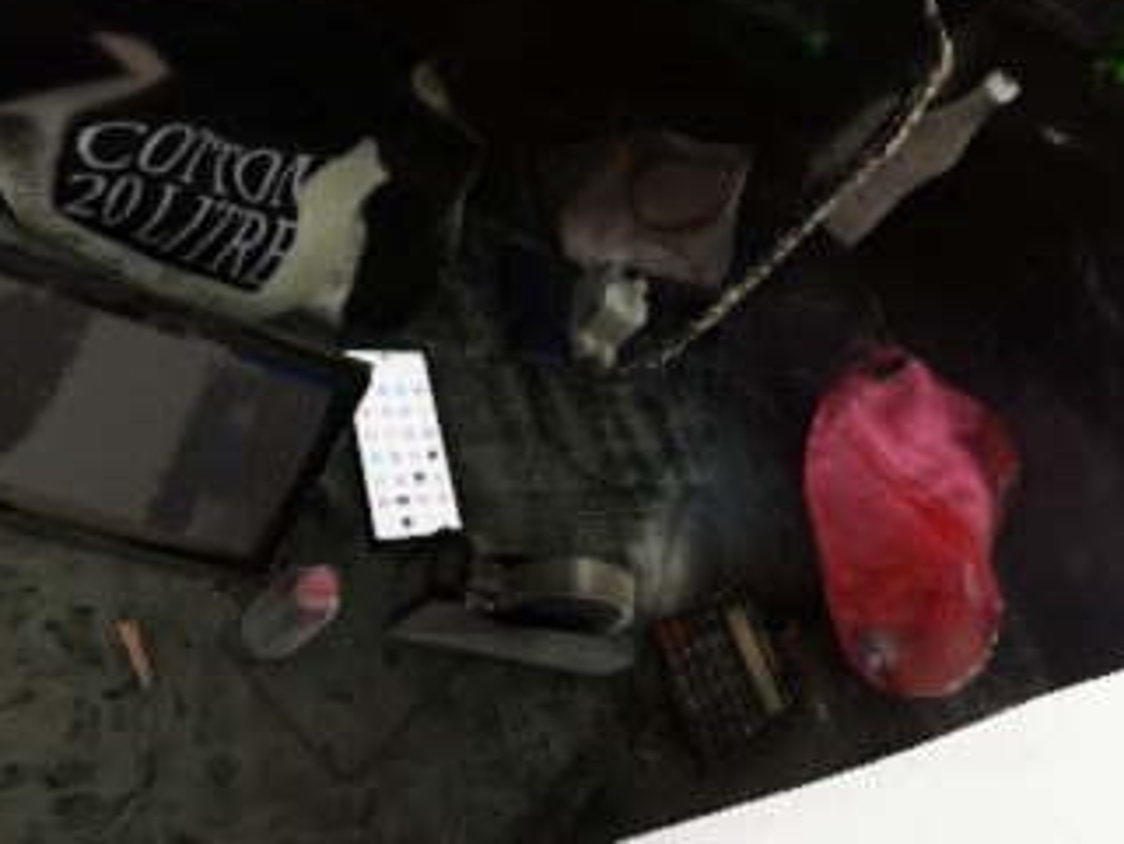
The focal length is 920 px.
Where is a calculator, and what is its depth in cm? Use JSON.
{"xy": [705, 670], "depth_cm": 79.9}
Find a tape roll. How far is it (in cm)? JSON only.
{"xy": [551, 576], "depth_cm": 64.5}
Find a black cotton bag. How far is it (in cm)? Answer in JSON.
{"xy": [145, 75], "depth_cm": 60.3}
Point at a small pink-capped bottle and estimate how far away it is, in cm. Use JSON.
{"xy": [271, 639], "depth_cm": 58.3}
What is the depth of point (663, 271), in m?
1.033
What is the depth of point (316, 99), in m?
0.656
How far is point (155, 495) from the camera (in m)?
0.584
